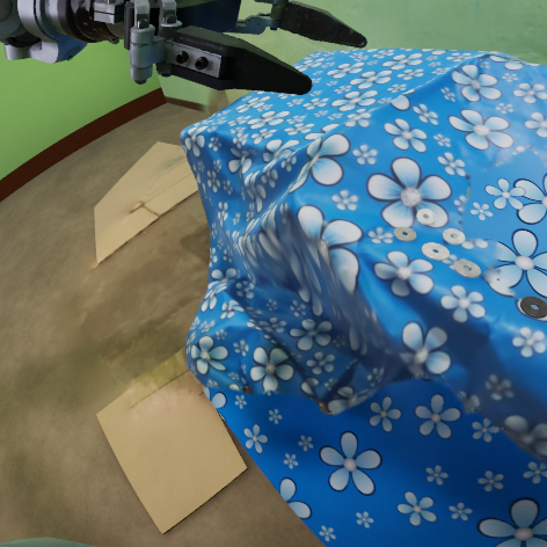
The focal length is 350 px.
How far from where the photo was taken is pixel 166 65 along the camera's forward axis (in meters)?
0.128

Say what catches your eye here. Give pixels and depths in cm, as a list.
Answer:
- flat beige rectangle (186, 452): 42.1 cm
- tan flattened cardboard (154, 189): 100.4 cm

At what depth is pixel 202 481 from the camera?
387mm

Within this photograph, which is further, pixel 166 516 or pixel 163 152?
pixel 163 152

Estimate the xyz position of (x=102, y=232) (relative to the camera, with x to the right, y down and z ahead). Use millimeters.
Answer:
(-486, -104, 907)

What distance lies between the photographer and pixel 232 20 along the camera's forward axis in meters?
0.173

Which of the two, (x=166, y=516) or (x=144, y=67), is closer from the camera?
(x=144, y=67)

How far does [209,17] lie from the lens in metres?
0.153

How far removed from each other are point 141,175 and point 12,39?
0.970m

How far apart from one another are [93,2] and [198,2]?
0.248 feet

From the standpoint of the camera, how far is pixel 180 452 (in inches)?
16.63

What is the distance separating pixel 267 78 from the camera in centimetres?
12.1

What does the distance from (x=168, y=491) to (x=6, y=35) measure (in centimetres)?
51.2

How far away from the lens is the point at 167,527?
0.349 meters

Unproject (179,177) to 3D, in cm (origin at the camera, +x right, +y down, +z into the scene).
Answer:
(-29.4, -28.3, 101.4)

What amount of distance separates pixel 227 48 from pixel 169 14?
40mm

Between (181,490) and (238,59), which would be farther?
(181,490)

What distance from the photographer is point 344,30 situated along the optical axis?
17.8 centimetres
